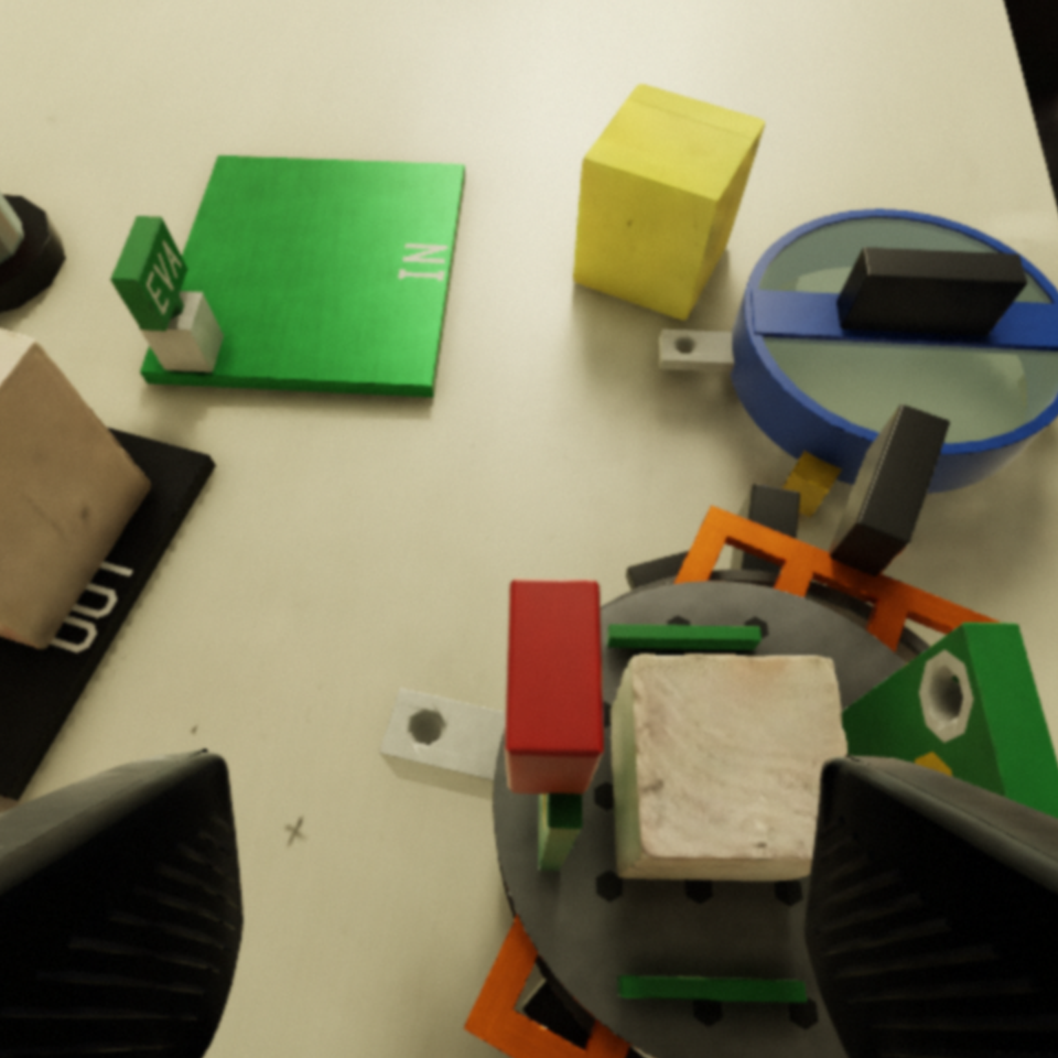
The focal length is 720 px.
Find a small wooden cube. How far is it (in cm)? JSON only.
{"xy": [744, 720], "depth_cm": 13.6}
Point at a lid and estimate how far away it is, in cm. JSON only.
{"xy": [901, 301], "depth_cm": 27.2}
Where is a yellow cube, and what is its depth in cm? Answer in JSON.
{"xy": [700, 169], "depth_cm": 29.5}
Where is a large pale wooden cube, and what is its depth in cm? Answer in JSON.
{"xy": [0, 443], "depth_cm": 22.5}
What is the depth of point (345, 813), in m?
0.251
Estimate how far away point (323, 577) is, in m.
0.288
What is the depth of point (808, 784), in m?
0.131
